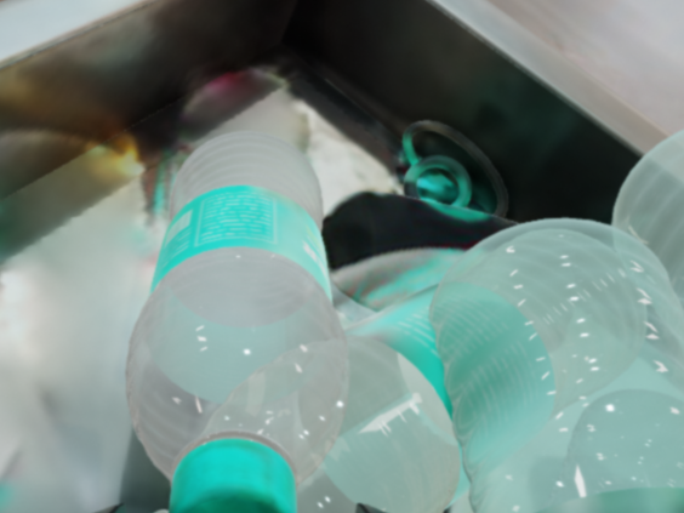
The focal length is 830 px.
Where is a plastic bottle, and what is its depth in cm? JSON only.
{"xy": [232, 302], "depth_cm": 23.0}
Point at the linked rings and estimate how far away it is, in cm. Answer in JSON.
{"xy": [417, 169], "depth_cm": 44.6}
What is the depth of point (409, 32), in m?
0.444
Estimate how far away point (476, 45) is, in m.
0.423
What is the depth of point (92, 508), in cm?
30.1
